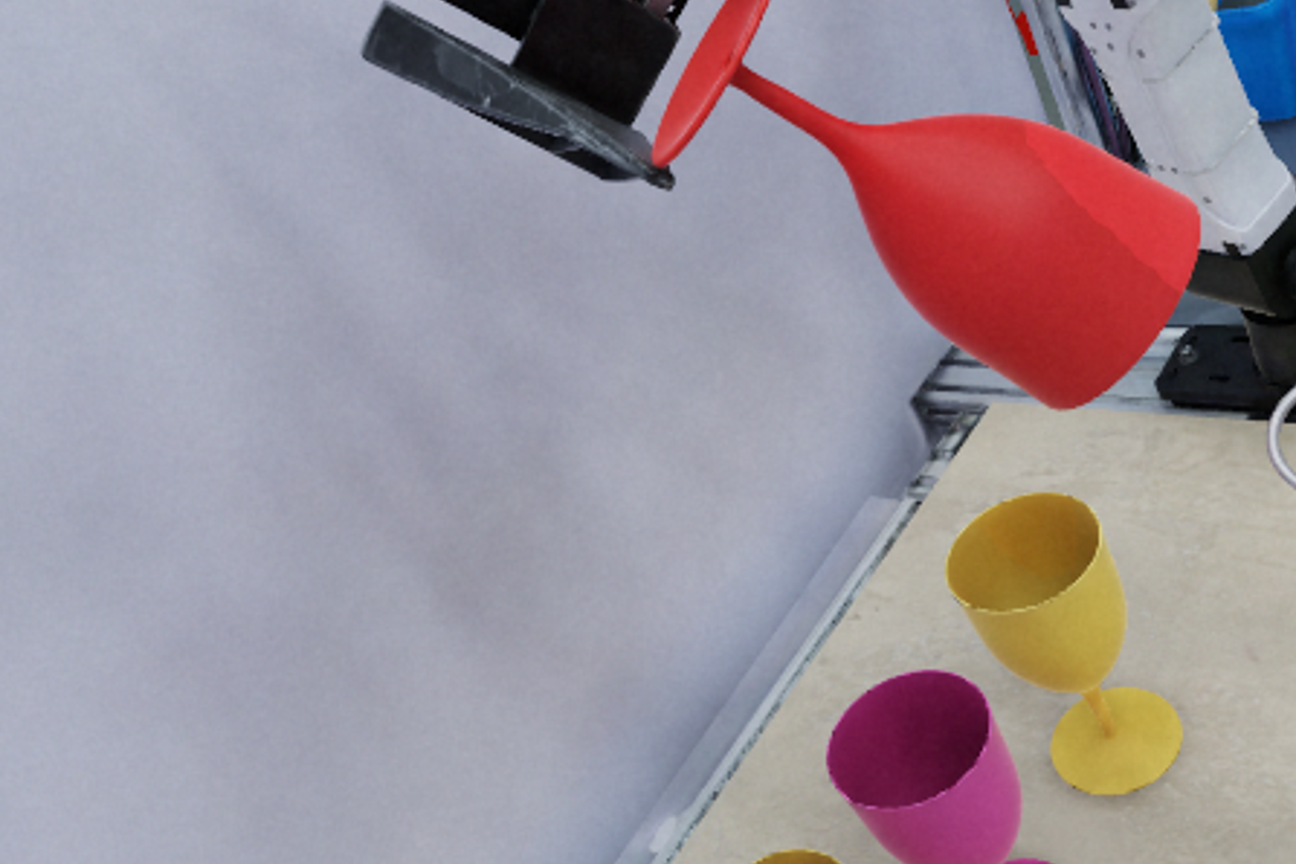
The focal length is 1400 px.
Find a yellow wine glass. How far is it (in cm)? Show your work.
Location: (1007, 563)
Edge pixels: (999, 504), (1141, 788)
Span in pixels = √((1141 - 999)² + (788 - 504)²) = 318 px
Physical span ≈ 18.3 cm
Depth = focal length · physical span / span in pixels = 1400 · 18.3 / 318 = 80.6 cm
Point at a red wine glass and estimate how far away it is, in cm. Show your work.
Location: (1022, 230)
Edge pixels: (690, 55), (1162, 327)
Span in pixels = √((1162 - 690)² + (327 - 55)²) = 545 px
Physical span ≈ 18.1 cm
Depth = focal length · physical span / span in pixels = 1400 · 18.1 / 545 = 46.5 cm
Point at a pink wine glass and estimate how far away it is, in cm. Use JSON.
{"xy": [937, 784], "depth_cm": 73.4}
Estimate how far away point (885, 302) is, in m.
1.102
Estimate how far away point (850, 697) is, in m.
0.938
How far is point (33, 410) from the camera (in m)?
0.654
